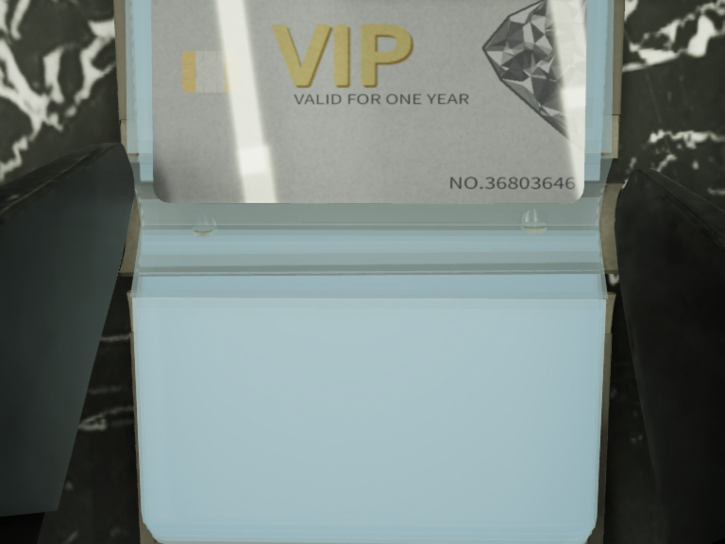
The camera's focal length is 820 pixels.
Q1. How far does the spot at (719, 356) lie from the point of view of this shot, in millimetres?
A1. 107

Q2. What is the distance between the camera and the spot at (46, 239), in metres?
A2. 0.119

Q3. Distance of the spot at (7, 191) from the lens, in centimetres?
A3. 11.8

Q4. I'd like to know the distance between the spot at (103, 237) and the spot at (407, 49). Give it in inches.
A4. 2.7

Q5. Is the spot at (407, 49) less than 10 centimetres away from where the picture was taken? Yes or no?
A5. no

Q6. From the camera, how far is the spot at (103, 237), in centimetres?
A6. 14.1

